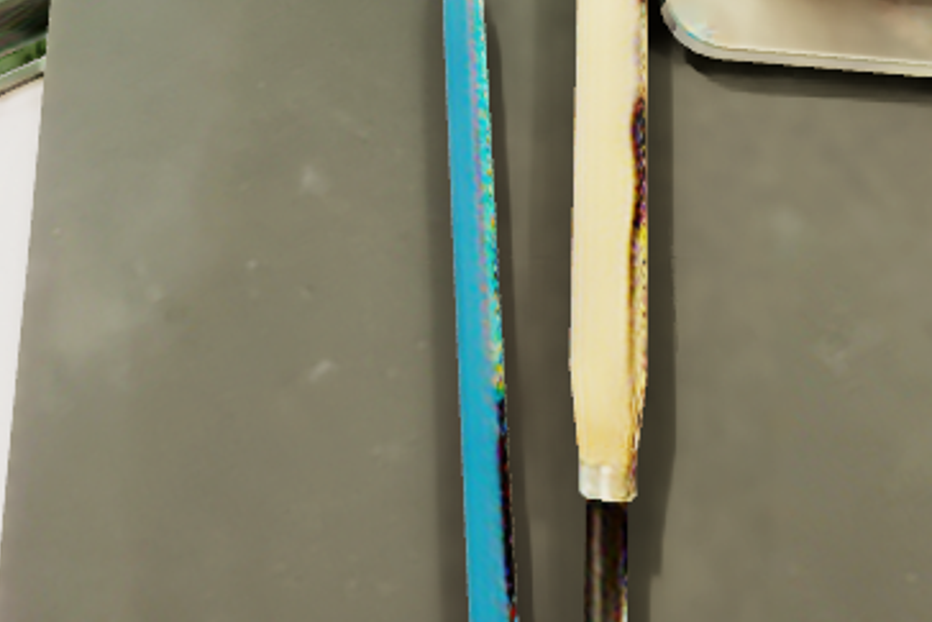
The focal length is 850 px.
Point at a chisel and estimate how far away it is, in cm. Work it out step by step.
Pixel: (610, 157)
Edges: (571, 287), (647, 287)
Apparent size = 647 - 571 = 76 px
Real size ≈ 1.2 cm
Distance from the camera = focal length · real size / apparent size = 850 · 1.2 / 76 = 13.4 cm
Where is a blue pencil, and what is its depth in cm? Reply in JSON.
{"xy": [487, 536], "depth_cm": 13.1}
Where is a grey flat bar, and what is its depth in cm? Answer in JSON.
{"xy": [833, 19], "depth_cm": 15.8}
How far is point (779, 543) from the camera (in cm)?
13.9
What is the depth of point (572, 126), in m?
0.158
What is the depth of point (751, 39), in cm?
15.7
